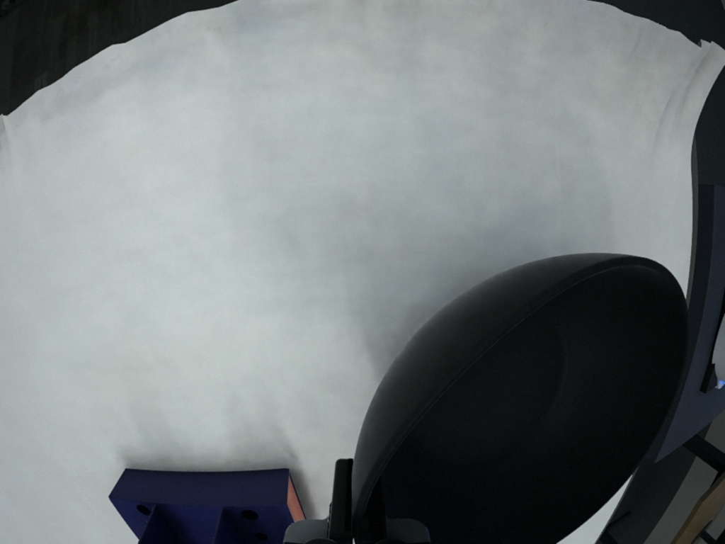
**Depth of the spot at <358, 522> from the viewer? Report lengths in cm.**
8.1 centimetres

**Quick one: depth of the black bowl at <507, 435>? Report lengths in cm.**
17.2 centimetres

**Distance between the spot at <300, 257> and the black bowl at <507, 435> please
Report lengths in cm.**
15.5 centimetres

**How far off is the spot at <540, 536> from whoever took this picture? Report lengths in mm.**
131 millimetres

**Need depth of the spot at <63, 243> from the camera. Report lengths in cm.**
13.9 centimetres

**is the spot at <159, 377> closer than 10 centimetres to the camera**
No

